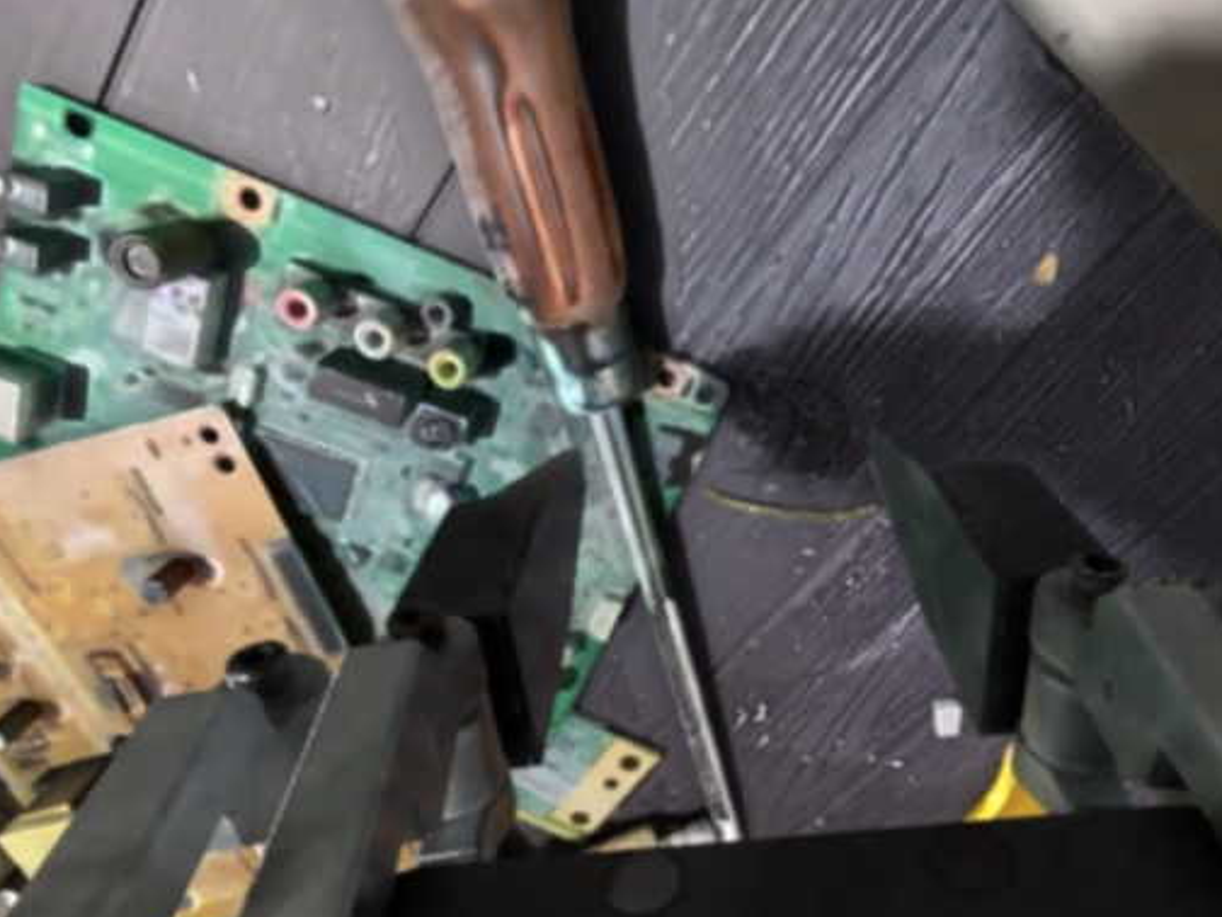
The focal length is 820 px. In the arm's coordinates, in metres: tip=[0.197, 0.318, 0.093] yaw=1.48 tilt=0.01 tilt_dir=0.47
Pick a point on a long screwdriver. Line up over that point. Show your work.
Long screwdriver: at (493, 42)
Spot straight below the gripper: (712, 356)
Gap right in the picture: about -0.032 m
Gap up in the picture: about 0.063 m
Picture right, in the arm's axes = (cos(yaw), sin(yaw)) = (cos(1.48), sin(1.48)) = (0.091, 0.996)
Picture up, in the arm's axes = (-sin(yaw), cos(yaw)) = (-0.996, 0.091)
Move = gap right * picture right + gap up * picture up = -0.032 * (0.091, 0.996) + 0.063 * (-0.996, 0.091) = (-0.066, -0.026) m
Goal = tip + move = (0.197, 0.318) + (-0.066, -0.026) = (0.131, 0.292) m
Length of the move = sqrt((-0.066)^2 + (-0.026)^2) = 0.071 m
Lined up before the move (within 0.02 m)? 0.071 >= 0.02, so no
